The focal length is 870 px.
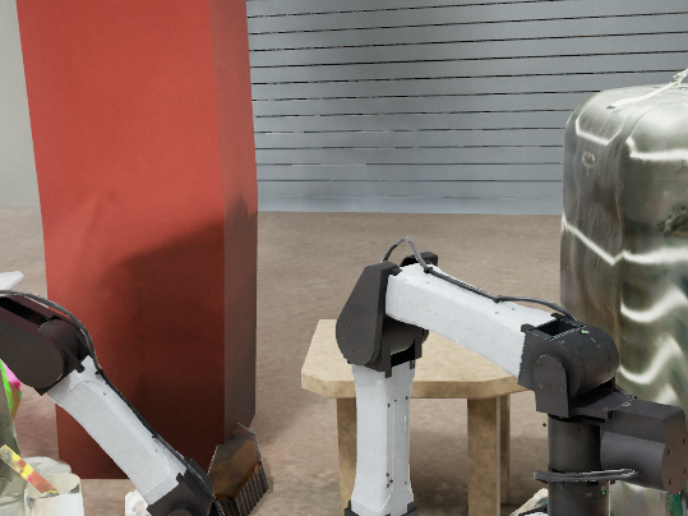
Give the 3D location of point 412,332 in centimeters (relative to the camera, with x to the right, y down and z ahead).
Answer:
(7.8, 8.4, 97.8)

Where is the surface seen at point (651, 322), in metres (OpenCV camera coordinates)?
(0.354, 0.074, 0.992)

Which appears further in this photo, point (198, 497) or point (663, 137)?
point (198, 497)

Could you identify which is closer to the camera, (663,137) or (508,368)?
(508,368)

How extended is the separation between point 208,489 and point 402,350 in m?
0.338

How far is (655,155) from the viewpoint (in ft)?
3.136

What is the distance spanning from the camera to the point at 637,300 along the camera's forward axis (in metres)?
0.998

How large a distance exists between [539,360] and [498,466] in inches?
19.16

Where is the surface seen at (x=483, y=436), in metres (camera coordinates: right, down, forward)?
(0.192, 0.246, 1.196)

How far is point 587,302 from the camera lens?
3.849 feet

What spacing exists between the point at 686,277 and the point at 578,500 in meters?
0.321

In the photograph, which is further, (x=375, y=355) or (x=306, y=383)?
(x=306, y=383)

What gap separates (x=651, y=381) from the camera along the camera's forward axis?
100.6 centimetres

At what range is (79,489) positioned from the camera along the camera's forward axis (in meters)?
1.247

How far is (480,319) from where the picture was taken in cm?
84.4

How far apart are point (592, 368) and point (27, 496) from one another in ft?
2.722

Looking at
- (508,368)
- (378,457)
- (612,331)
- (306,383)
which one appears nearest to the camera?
(508,368)

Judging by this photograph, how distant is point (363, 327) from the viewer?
3.101 feet

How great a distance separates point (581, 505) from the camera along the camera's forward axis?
31.06 inches

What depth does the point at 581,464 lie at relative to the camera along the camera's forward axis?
786 mm

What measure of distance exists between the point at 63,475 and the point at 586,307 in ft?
2.590

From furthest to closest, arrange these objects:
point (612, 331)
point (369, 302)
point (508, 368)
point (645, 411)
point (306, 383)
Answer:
1. point (306, 383)
2. point (612, 331)
3. point (369, 302)
4. point (508, 368)
5. point (645, 411)

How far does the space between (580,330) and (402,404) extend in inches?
10.35
